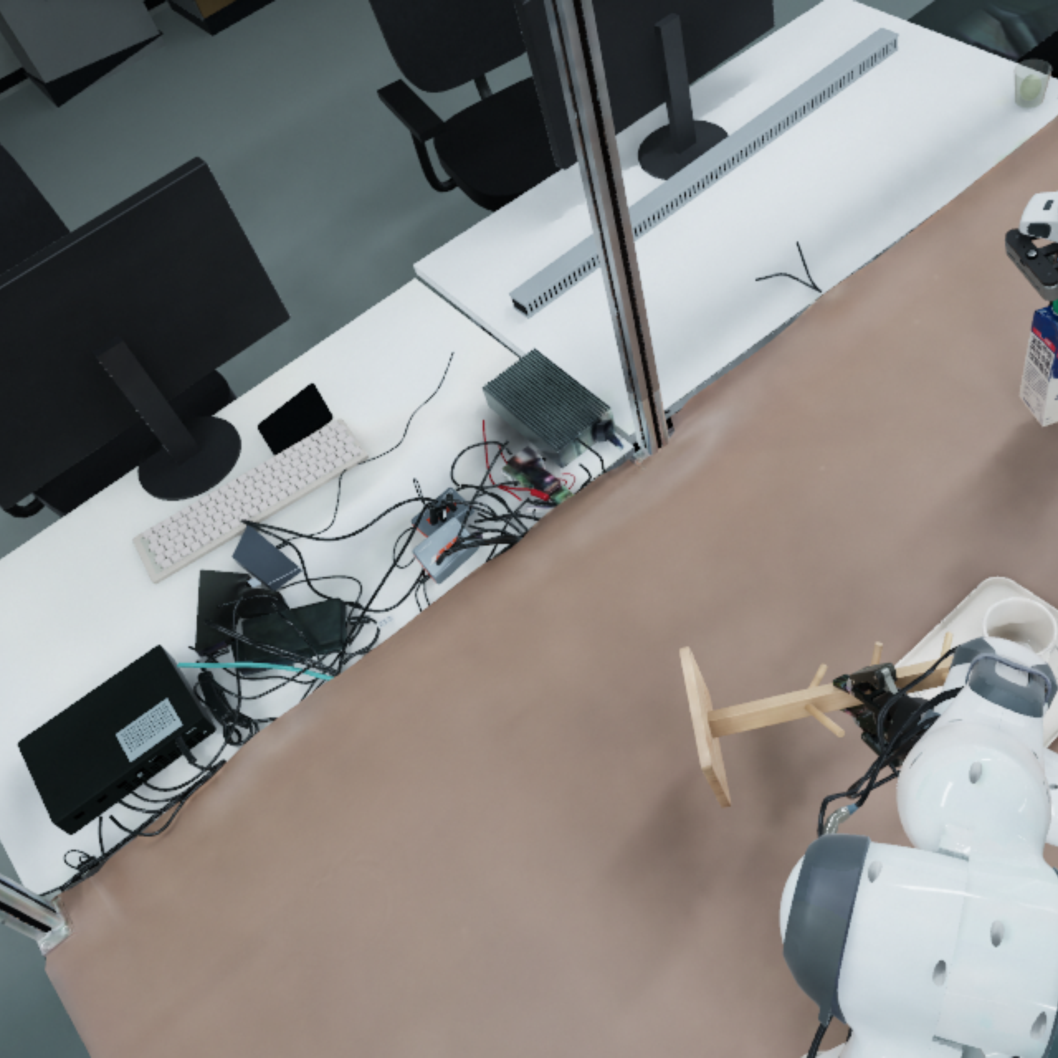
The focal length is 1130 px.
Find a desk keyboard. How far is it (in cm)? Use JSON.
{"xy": [219, 521], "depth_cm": 200.4}
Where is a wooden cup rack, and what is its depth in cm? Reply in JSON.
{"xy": [724, 726], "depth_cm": 138.9}
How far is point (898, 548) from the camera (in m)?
1.723
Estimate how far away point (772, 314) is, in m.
2.085
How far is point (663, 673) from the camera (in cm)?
166.5
